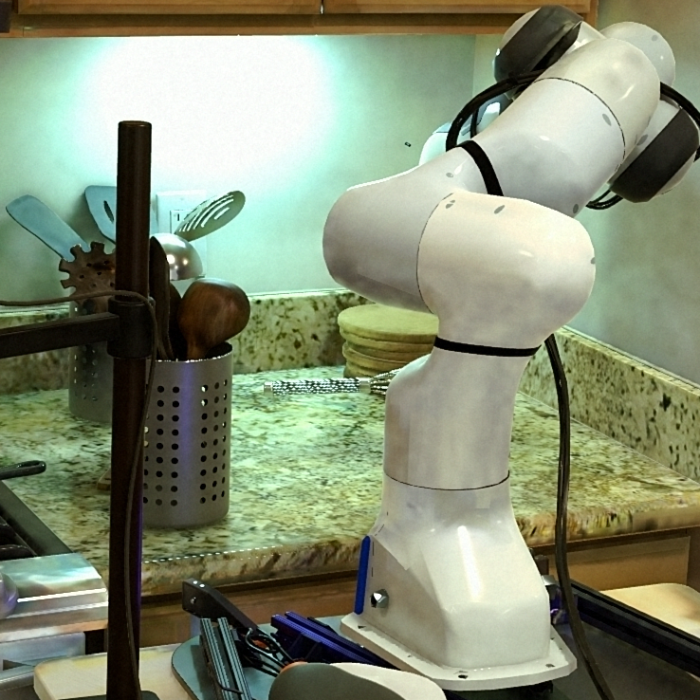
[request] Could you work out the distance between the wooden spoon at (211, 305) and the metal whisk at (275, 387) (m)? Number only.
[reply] 0.4
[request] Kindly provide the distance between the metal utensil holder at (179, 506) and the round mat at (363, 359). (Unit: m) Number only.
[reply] 0.6
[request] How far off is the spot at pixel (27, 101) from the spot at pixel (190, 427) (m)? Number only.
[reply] 0.6
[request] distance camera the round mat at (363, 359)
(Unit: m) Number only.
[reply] 2.7
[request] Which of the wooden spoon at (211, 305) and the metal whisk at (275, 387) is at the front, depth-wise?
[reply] wooden spoon
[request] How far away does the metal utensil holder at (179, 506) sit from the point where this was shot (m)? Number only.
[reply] 2.1
